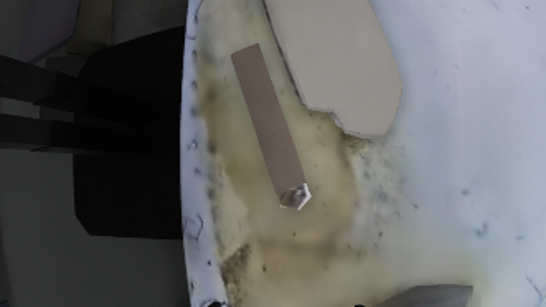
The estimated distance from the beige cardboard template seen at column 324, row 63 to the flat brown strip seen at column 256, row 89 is 6cm.
